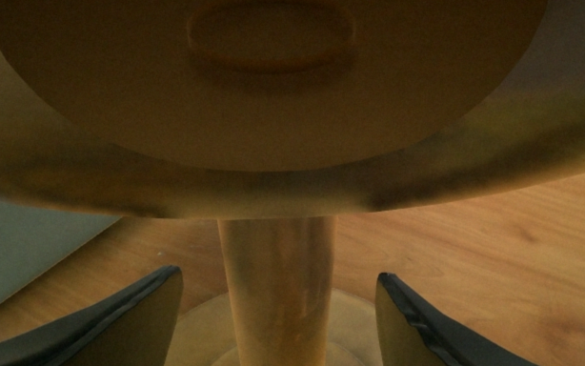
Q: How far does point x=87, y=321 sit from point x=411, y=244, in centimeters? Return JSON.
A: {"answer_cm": 22.2}
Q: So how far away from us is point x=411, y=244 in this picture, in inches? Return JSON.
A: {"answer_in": 11.2}
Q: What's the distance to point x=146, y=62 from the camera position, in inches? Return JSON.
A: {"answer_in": 2.7}
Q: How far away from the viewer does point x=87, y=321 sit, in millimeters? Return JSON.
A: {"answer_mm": 94}
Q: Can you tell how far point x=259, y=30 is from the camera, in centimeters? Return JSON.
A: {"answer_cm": 8.0}
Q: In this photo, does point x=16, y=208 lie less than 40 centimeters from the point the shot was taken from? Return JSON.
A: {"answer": true}
